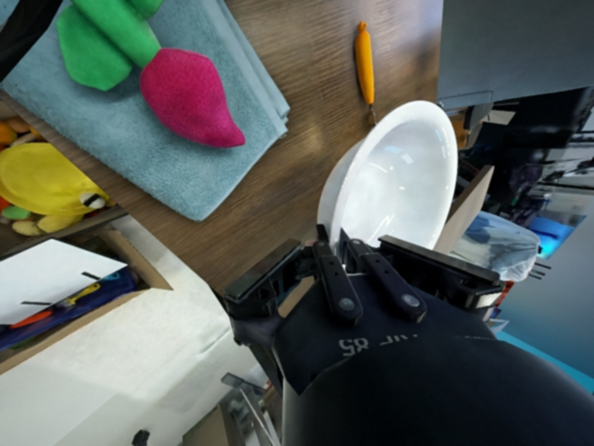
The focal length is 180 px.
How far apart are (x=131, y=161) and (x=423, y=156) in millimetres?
298

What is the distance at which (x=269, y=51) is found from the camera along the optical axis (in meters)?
0.20

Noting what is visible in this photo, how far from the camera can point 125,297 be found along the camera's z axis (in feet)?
2.11

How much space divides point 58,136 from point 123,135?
0.05m

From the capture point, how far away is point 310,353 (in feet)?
0.20

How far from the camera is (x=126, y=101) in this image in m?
0.14

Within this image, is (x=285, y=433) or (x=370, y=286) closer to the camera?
(x=285, y=433)

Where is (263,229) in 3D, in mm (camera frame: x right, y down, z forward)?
(-50, 10, 266)

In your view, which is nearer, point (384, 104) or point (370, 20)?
point (370, 20)

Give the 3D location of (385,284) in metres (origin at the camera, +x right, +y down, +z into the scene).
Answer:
(0.040, 0.028, 0.080)

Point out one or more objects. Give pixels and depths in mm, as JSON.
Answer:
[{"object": "orange handled fork", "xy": [365, 52], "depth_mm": 254}]

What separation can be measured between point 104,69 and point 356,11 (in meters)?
0.31

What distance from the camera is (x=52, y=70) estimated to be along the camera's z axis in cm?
11.5

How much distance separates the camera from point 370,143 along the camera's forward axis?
0.421 ft

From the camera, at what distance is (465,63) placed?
65.6 cm

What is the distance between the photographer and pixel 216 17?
0.15 metres

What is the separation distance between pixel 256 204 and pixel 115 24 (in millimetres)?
176

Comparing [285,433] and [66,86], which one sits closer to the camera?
[285,433]
